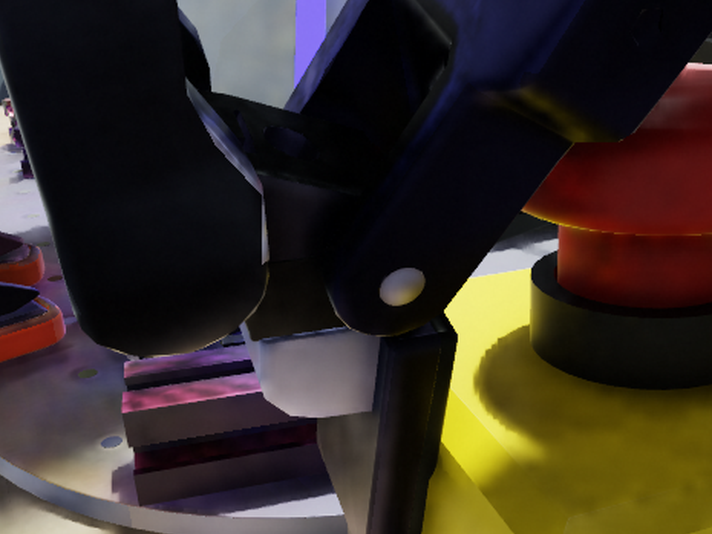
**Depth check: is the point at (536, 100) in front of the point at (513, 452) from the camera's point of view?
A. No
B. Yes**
B.

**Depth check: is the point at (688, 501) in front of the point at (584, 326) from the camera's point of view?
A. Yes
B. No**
A.

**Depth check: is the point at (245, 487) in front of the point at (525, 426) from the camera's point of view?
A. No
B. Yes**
A.

